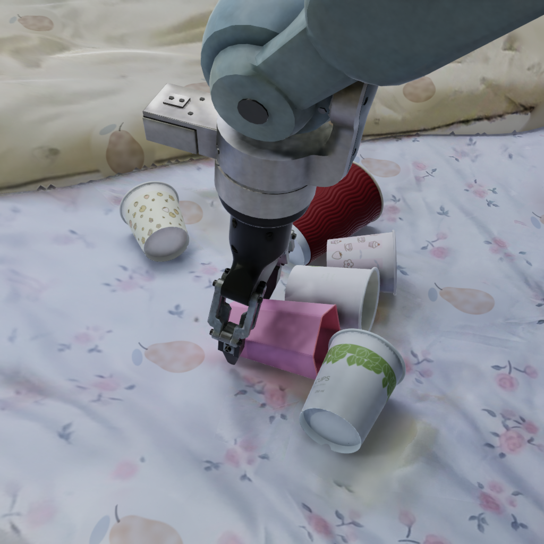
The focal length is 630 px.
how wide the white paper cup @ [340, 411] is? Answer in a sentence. That'd be about 6.0 cm.
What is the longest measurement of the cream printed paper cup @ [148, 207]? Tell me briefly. About 9.2 cm, I think.
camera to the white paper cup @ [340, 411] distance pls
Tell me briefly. 48.3 cm from the camera.
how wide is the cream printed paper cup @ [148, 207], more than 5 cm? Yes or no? Yes
